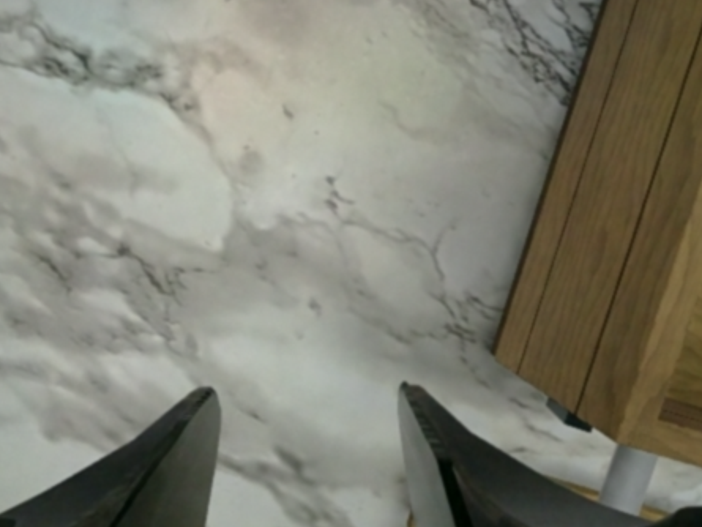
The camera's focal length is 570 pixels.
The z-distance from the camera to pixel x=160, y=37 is 0.24 metres.
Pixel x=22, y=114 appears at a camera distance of 0.24 metres.
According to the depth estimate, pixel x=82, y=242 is 0.24 metres from the camera.
